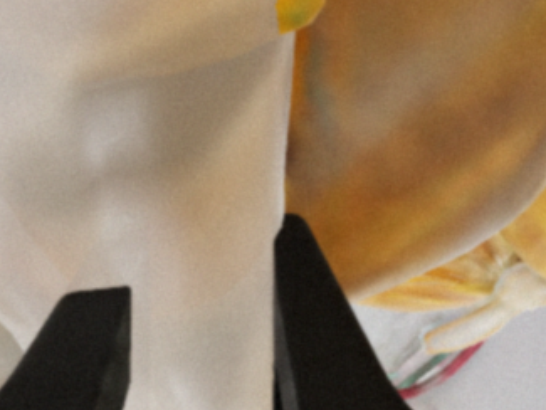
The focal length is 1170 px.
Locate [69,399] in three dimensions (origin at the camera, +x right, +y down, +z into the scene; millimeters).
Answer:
(-15, 15, 88)

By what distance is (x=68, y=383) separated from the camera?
90 mm

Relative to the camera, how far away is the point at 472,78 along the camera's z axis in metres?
0.125

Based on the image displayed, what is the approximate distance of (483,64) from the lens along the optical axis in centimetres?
12.4

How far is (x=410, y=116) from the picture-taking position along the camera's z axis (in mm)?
125

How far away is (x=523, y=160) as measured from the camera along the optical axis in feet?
0.467

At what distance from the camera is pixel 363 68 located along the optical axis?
0.388 feet

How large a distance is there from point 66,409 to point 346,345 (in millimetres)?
24

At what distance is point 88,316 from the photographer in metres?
0.100

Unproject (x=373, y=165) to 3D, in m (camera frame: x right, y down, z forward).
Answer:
(0.011, -0.004, 0.129)

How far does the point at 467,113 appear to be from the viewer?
0.128m

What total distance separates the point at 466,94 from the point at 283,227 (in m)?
0.026

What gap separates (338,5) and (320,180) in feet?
0.077
